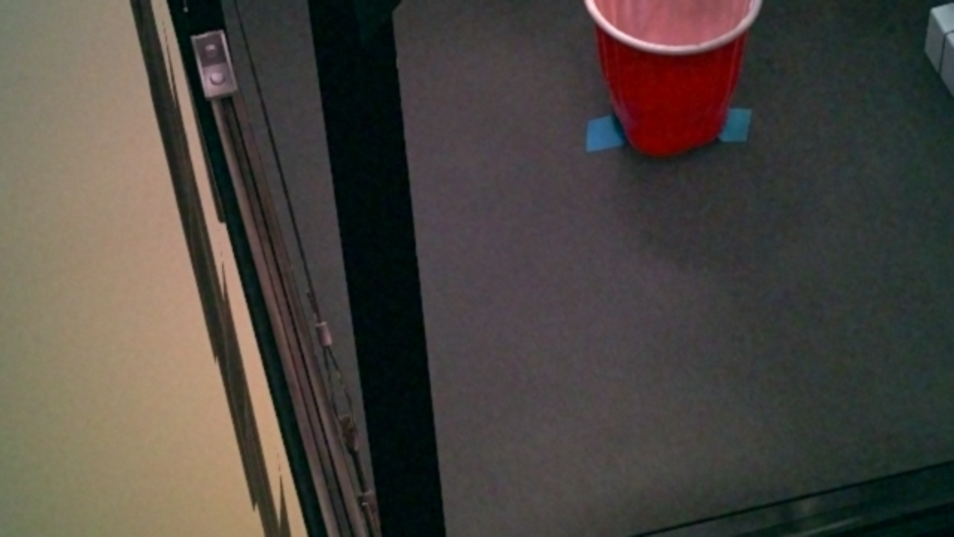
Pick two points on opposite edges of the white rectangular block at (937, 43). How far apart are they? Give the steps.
Physical size ≈ 4.1 cm
Opposite edges: (934, 69), (944, 4)
Apparent size = √((944 - 934)² + (69 - 4)²) = 66 px
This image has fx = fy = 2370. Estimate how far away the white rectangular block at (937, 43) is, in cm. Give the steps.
Distance = focal length · physical size / apparent size = 2370 · 4.1 / 66 = 147.2 cm
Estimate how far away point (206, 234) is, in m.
1.758
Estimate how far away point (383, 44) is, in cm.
63.7
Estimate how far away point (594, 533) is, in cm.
123.6
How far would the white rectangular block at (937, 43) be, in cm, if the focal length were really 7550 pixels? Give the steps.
Distance = focal length · physical size / apparent size = 7550 · 4.1 / 66 = 469.0 cm
